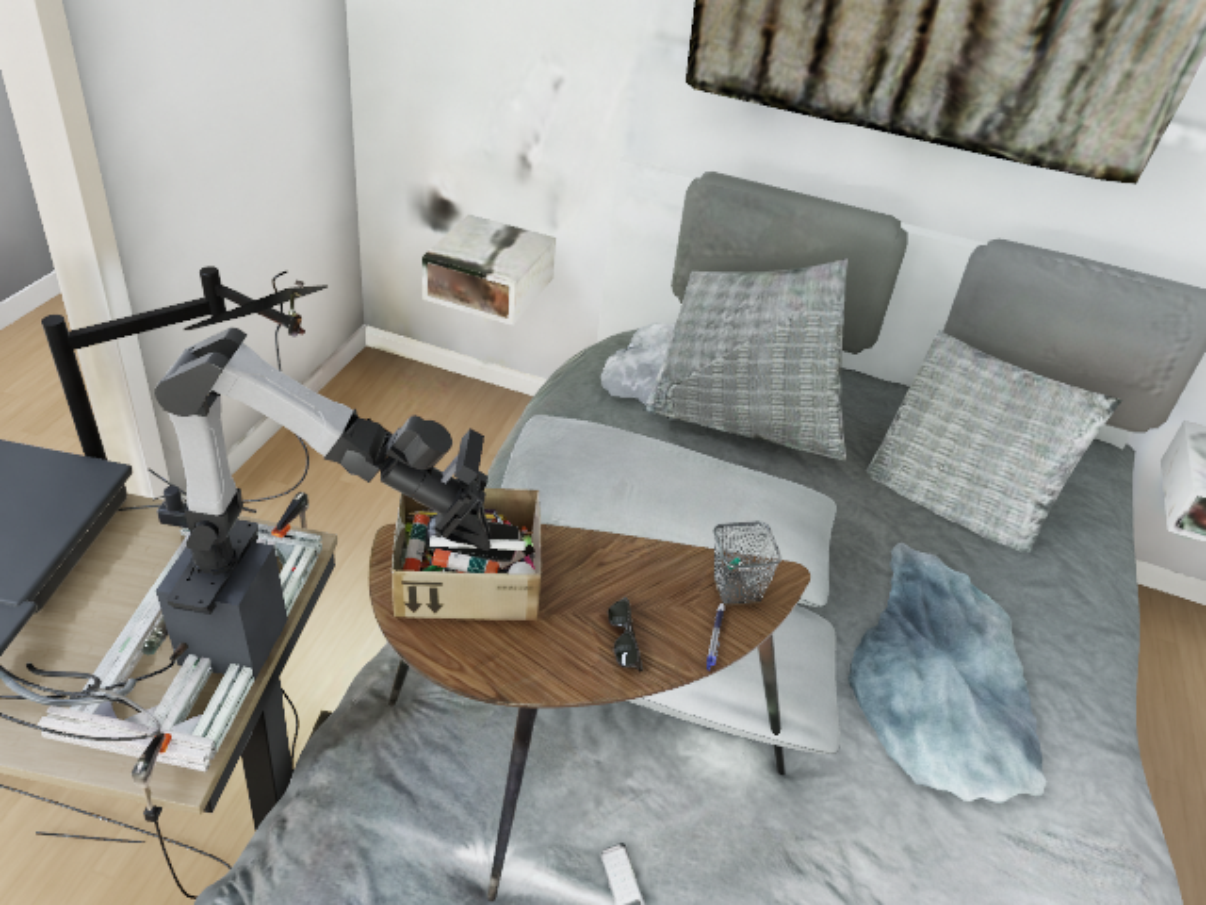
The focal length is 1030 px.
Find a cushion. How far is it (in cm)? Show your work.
Location: (764, 362)
Edge pixels: (665, 357), (841, 359)
Size in the image = √((841 − 665)² + (359 − 357)²) = 176 px
Actual size ≈ 46.2 cm
Distance from the camera = focal length × actual size ÷ size in the image = 1030 × 46.2 ÷ 176 = 270.4 cm
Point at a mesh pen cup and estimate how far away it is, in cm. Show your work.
Location: (732, 594)
Edge pixels: (714, 564), (781, 561)
Size in the image = √((781 − 714)² + (564 − 561)²) = 67 px
Actual size ≈ 11.3 cm
Distance from the camera = focal length × actual size ÷ size in the image = 1030 × 11.3 ÷ 67 = 173.7 cm
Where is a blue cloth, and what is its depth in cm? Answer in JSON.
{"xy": [939, 719], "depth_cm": 211.9}
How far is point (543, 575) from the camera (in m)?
1.739
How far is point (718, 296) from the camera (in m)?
2.733
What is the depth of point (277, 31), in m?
2.841
